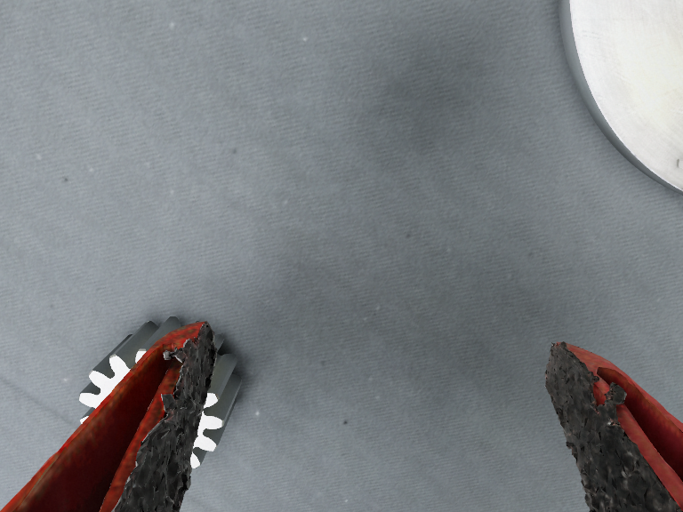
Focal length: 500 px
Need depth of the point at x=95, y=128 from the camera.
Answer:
14.9 cm
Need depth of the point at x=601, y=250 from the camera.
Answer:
15.5 cm
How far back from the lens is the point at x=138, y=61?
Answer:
14.4 cm
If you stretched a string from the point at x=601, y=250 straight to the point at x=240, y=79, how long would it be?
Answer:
12.0 cm
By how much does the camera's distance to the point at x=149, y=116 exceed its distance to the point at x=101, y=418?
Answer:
7.7 cm
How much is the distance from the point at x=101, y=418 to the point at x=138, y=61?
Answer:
11.0 cm
